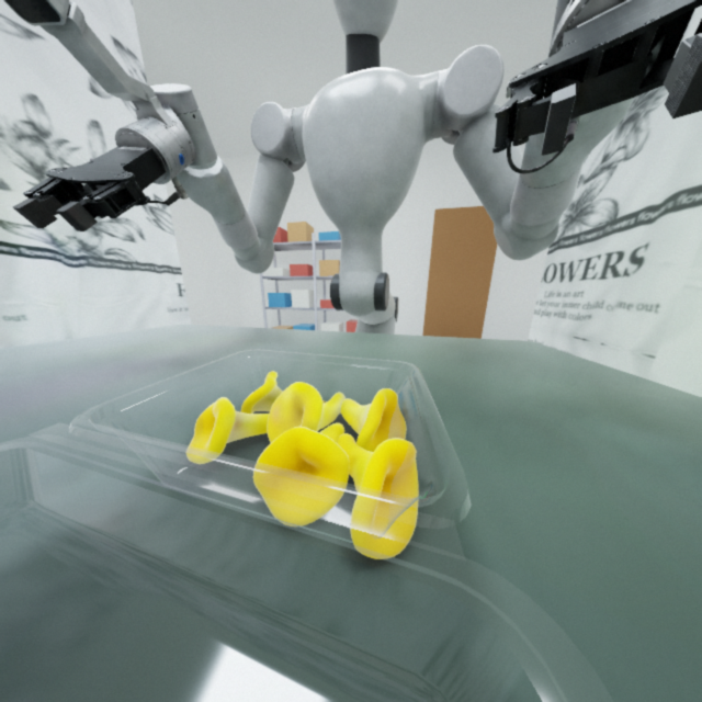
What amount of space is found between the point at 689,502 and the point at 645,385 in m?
0.220

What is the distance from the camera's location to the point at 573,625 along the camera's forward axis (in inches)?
2.50

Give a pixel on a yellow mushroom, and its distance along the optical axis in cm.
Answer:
(382, 409), 12.8 cm

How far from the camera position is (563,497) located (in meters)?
0.104

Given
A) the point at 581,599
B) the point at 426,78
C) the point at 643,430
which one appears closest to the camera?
the point at 581,599

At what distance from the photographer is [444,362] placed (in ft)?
1.031

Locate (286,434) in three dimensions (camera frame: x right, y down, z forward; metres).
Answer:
(-0.031, 0.040, 0.101)

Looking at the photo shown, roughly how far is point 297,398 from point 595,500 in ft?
0.533

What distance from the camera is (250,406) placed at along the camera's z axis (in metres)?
0.151

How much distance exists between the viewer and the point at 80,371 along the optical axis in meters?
0.264

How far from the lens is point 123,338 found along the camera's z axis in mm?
457

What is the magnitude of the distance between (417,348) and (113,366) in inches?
17.97

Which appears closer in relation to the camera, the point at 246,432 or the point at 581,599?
the point at 581,599

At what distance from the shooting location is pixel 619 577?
0.245 ft

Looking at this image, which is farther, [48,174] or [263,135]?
[263,135]

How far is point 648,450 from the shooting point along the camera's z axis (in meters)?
0.137

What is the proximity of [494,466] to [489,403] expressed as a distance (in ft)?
0.289

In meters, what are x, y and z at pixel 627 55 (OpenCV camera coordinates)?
(0.143, -0.152, 0.109)
